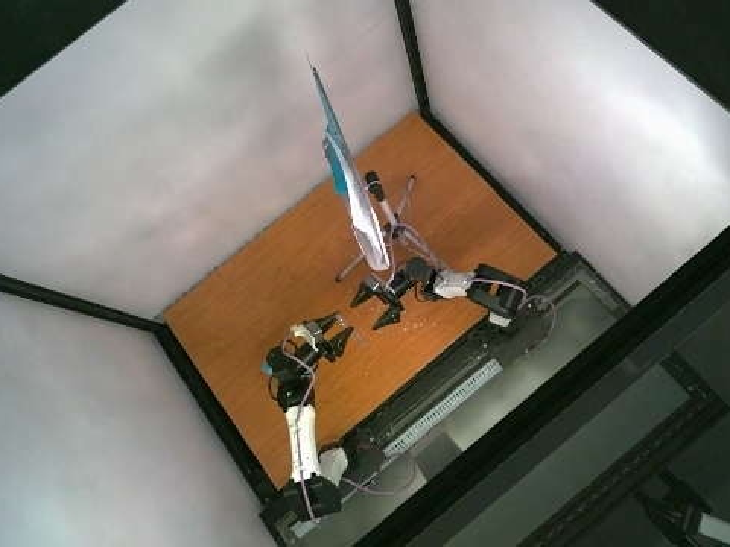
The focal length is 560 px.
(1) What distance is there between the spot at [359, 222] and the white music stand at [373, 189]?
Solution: 27 cm
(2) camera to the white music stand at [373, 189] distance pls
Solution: 130 cm
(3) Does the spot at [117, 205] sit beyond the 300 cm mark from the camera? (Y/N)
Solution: N
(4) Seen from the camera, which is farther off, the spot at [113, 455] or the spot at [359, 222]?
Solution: the spot at [113, 455]
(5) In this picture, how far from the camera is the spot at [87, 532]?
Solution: 109 cm
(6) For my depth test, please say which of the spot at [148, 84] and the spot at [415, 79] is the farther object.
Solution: the spot at [415, 79]
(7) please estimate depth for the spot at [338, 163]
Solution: 136 cm
